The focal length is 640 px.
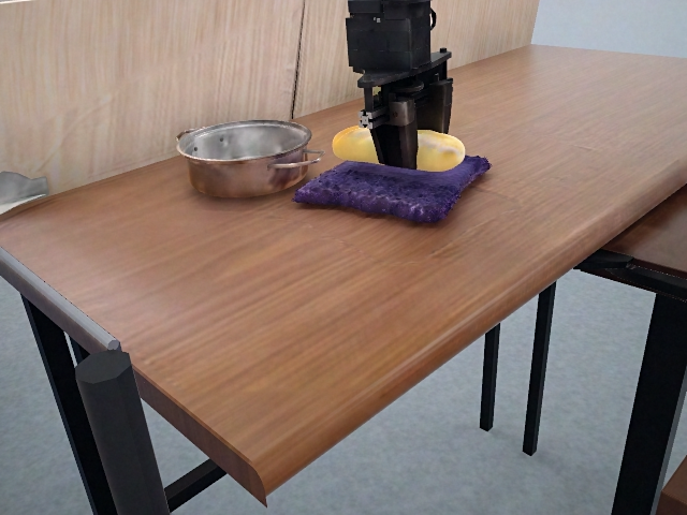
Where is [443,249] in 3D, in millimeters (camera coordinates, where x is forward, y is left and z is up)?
(377, -59, 5)

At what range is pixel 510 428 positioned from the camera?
1266mm

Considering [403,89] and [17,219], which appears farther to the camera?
[17,219]

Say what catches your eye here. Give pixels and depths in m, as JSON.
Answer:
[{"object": "metal pot", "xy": [220, 163], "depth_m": 0.448}, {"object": "bread", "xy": [436, 152], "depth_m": 0.409}]

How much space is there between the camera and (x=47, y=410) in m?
1.388

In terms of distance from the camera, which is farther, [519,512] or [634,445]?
[519,512]

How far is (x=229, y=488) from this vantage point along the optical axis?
116.7 centimetres

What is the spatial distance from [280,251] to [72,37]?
0.240 meters

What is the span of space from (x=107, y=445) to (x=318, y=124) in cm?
48.0

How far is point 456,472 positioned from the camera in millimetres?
1173

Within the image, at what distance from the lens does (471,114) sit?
0.631 metres

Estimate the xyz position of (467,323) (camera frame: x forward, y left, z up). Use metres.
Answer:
(0.310, -0.060, -0.032)

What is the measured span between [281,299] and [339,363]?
2.54 inches

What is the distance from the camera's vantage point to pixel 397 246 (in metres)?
0.384

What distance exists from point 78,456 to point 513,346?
1.113 m

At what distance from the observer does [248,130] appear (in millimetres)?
534

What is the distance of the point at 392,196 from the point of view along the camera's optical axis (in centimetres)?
41.9

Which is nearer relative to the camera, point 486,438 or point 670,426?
point 670,426
